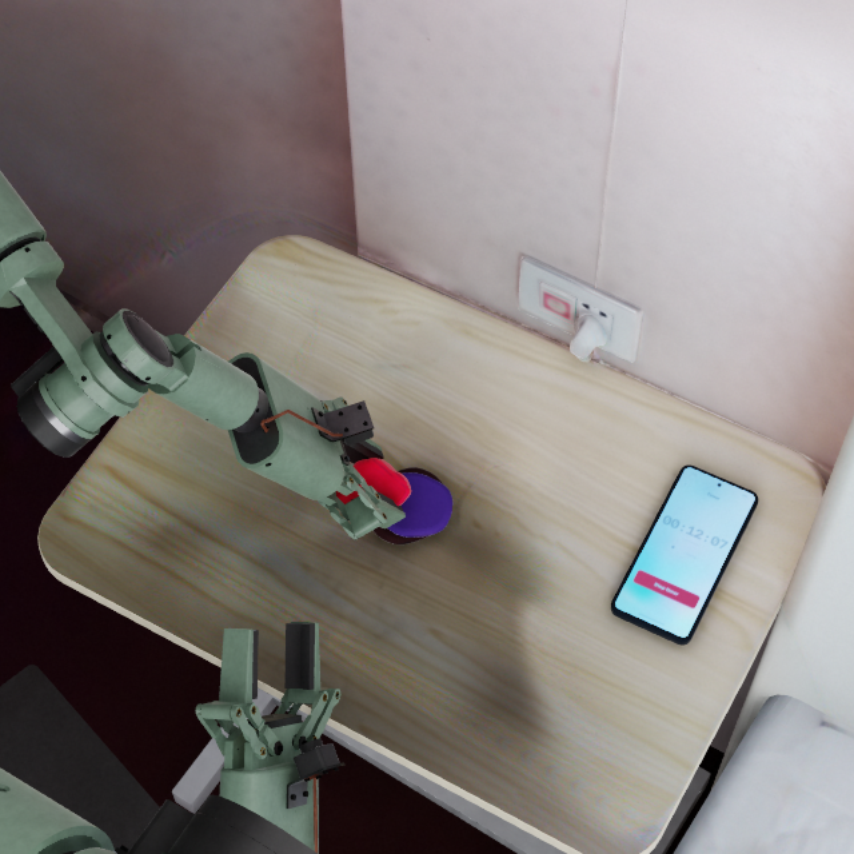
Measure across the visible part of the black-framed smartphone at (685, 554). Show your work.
Real span ~ 7.5 cm
Edges: (647, 535), (724, 573)
Span in pixels = sqrt((724 - 647)**2 + (573 - 535)**2) = 86 px
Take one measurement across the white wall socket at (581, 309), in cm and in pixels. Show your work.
Real span ~ 12.3 cm
Edges: (519, 281), (640, 337)
Span in pixels = sqrt((640 - 519)**2 + (337 - 281)**2) = 133 px
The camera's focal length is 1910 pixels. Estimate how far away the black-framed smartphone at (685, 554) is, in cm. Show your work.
Distance from the camera = focal length * real span / span in pixels = 1910 * 7.5 / 86 = 166.6 cm
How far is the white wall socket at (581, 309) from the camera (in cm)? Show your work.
Distance from the camera = focal length * real span / span in pixels = 1910 * 12.3 / 133 = 176.6 cm
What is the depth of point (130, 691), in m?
2.323
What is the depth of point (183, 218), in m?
2.224
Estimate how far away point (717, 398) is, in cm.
172.4
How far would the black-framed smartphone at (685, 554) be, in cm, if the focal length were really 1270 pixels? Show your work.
Distance from the camera = focal length * real span / span in pixels = 1270 * 7.5 / 86 = 110.8 cm
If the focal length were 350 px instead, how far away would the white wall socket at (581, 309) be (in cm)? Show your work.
Distance from the camera = focal length * real span / span in pixels = 350 * 12.3 / 133 = 32.4 cm
